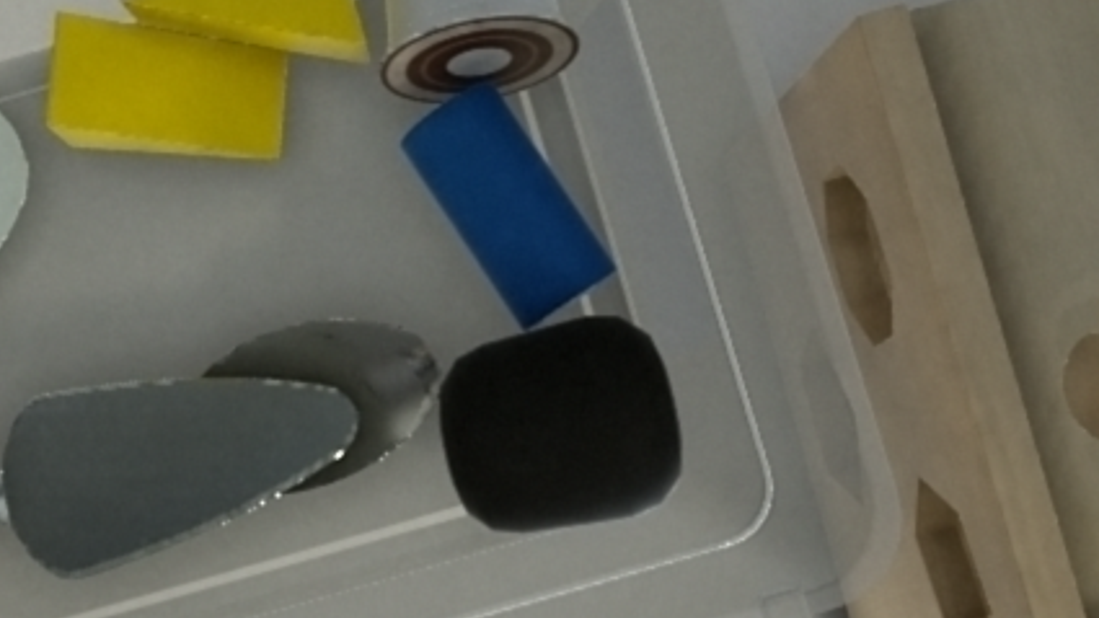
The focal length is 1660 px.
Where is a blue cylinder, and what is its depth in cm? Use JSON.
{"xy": [518, 190], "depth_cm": 40.4}
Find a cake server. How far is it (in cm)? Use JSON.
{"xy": [68, 502], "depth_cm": 41.7}
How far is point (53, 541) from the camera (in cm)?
41.5
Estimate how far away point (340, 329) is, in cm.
42.0
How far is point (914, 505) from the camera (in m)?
0.34
